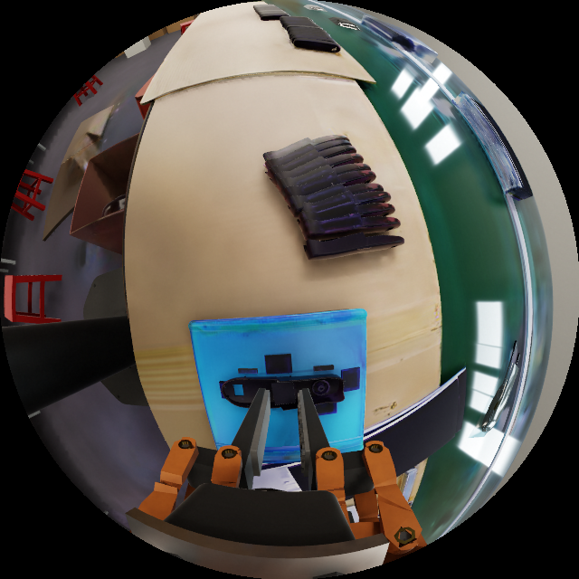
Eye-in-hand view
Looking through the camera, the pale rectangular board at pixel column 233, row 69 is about 181mm away.
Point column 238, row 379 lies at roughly 146mm from the camera.
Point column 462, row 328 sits 210mm from the camera.
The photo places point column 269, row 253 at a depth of 180mm.
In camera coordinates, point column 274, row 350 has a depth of 156mm.
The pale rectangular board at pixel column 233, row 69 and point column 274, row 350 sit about 435mm from each other.
